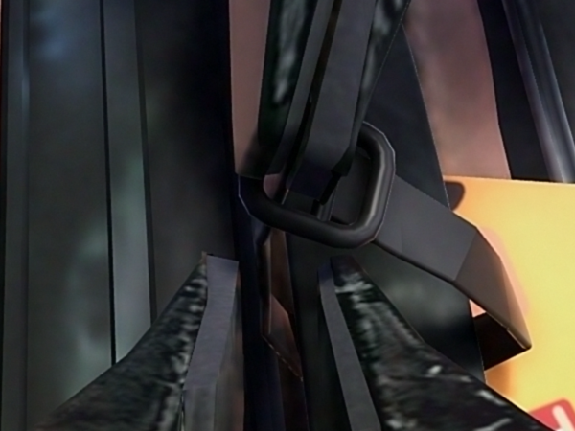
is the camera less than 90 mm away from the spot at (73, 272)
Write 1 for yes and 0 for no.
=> 0
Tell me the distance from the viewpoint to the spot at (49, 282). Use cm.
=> 19.7 cm
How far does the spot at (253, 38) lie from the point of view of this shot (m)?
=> 0.116 m
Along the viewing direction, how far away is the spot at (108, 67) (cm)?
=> 21.7 cm
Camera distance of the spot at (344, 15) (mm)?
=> 109 mm
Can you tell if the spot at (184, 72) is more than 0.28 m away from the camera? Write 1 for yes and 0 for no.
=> 0
